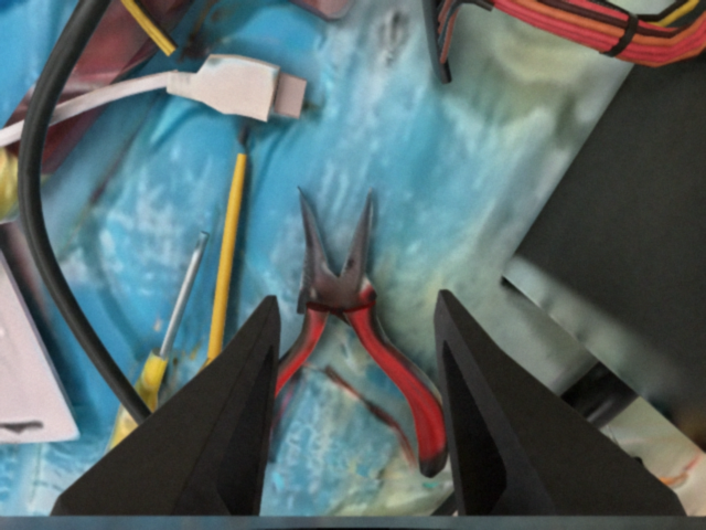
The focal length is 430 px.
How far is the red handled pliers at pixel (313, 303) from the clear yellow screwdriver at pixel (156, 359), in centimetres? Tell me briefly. I'd say 7.1 cm.
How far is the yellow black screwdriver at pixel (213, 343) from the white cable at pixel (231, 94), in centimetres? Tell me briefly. I'd say 10.0 cm.
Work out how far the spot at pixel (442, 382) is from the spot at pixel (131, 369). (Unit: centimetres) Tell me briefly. The distance is about 14.8 cm.
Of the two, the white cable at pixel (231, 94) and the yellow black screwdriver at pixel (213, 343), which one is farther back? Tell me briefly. The yellow black screwdriver is deeper.
